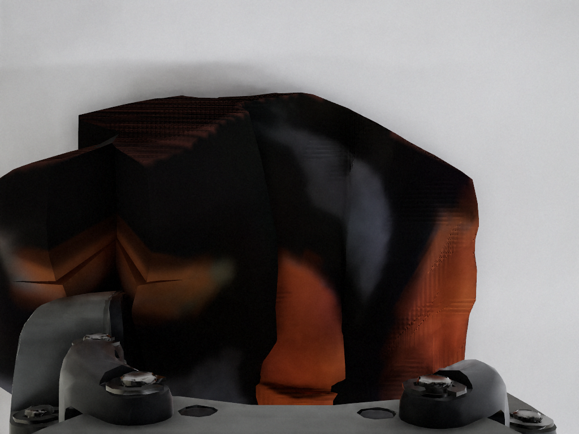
[request] Distance of the surface at (203, 208) from the lens (millimeters)? Just the number.
[reply] 142
[request] How far does the camera sit from the surface at (317, 172) (millimeters)? Just the number.
[reply] 158
[request] What depth would a depth sensor at the camera report for the surface at (210, 3) (millimeters)? Just the number.
[reply] 191
